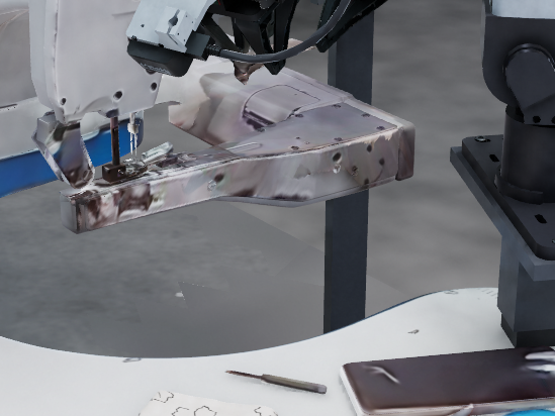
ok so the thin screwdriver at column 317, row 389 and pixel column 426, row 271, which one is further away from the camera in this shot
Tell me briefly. Pixel column 426, row 271 sits farther back.
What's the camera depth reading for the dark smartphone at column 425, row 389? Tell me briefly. 1.1 m or so.
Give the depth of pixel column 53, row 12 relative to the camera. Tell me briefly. Roughly 1.3 m from the viewpoint.
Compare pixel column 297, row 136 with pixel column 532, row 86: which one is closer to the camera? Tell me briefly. Going with pixel column 532, row 86.
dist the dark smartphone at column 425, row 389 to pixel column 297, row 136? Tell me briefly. Best guess: 0.4 m.
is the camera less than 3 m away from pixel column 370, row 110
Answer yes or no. Yes.
